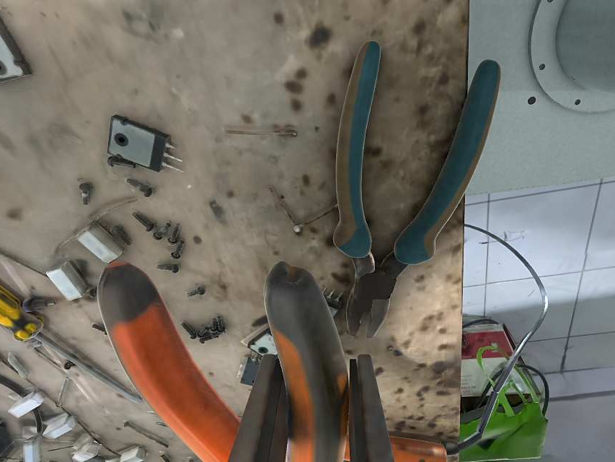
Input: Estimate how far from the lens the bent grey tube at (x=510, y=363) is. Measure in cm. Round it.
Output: It's 35 centimetres away.
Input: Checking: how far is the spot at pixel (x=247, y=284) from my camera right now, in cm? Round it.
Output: About 24 centimetres from the camera.
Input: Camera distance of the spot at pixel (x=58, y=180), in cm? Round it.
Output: The camera is 21 centimetres from the spot at pixel (x=58, y=180).
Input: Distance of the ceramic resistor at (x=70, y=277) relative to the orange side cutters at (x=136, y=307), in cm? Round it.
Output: It's about 16 centimetres.
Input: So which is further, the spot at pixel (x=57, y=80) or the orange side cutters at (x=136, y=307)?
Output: The spot at pixel (x=57, y=80) is further.
